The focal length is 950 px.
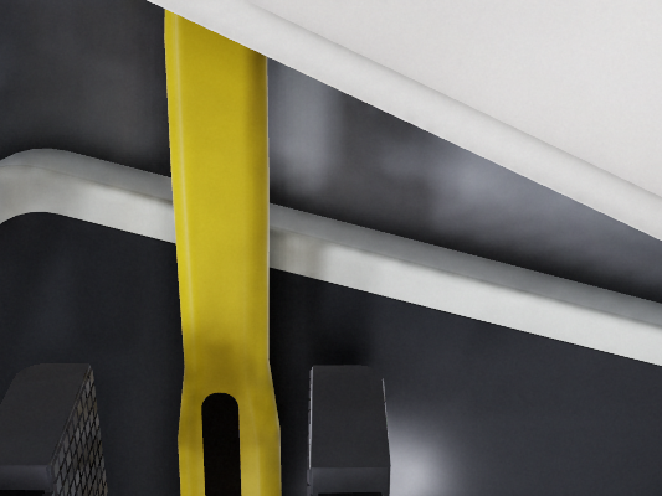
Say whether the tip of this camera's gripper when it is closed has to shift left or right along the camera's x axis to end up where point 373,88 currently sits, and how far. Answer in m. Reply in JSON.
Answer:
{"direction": "right", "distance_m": 0.017}

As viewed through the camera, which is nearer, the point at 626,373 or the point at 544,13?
the point at 544,13

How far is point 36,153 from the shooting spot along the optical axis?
0.126m

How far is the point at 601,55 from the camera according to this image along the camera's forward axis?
0.063 meters

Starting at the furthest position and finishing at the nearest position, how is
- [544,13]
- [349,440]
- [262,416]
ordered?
[262,416]
[349,440]
[544,13]

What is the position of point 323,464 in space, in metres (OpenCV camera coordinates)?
(-0.001, 0.020, 0.089)

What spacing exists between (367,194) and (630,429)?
0.047 m

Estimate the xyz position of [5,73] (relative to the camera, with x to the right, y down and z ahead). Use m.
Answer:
(-0.043, -0.023, 0.127)

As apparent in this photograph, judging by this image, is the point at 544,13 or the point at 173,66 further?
the point at 173,66

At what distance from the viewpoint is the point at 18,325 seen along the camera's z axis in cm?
12.3

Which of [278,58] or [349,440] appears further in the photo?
[349,440]

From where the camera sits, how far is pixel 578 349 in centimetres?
12.4

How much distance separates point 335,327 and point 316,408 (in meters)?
0.026

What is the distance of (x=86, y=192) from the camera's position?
0.118 m

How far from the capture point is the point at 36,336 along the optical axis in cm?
12.3

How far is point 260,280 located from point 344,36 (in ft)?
0.175

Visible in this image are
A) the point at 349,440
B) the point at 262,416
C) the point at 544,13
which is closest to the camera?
the point at 544,13

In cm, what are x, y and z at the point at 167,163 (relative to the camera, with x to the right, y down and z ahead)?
(-2.2, -1.2, 13.1)

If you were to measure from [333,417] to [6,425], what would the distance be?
32mm

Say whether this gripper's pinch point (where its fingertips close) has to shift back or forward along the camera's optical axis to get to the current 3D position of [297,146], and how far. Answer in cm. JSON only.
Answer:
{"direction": "forward", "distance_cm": 2.3}

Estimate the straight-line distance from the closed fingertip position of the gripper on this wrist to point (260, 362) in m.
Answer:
0.014

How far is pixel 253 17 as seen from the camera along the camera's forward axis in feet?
0.212

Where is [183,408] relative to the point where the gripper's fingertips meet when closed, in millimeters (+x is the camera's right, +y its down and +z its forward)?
(-4, -2, 13)

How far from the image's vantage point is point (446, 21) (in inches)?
2.50

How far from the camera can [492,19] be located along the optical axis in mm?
63
